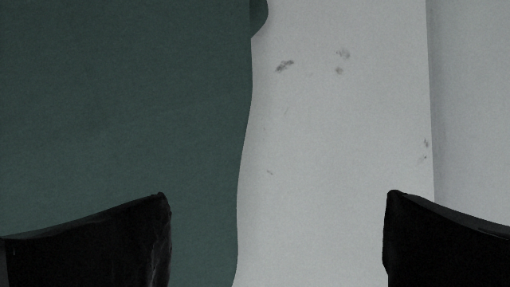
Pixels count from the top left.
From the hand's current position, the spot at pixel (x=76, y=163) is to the left.
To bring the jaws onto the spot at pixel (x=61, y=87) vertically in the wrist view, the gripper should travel 3.4cm up.
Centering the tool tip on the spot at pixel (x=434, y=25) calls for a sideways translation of 19.0cm right.
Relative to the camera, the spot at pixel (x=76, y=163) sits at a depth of 21.1cm.
